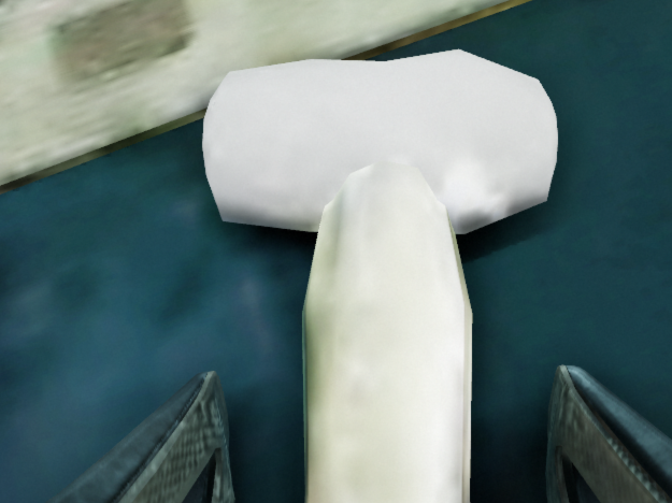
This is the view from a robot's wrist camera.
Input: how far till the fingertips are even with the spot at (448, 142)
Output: 1.8cm.
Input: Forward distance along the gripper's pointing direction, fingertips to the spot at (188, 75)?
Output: 5.8cm.
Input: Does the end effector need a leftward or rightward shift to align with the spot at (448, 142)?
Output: Right.
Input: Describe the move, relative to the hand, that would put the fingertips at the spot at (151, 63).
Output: Left 5.0cm, then up 4.0cm, then forward 6.1cm.
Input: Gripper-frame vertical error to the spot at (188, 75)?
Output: Up 3.8cm.
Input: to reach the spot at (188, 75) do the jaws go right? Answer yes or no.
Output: No.
